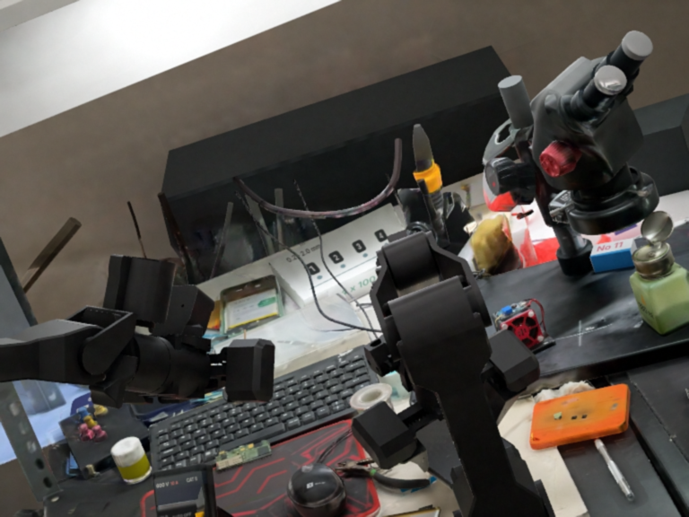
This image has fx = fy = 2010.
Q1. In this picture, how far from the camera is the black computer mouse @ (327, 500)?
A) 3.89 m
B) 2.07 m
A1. B

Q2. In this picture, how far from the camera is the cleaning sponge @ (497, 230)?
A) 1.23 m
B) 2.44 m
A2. B

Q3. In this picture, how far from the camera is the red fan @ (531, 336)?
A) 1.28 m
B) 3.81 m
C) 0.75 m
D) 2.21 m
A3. D

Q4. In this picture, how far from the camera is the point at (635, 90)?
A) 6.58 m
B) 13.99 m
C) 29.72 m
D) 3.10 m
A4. D

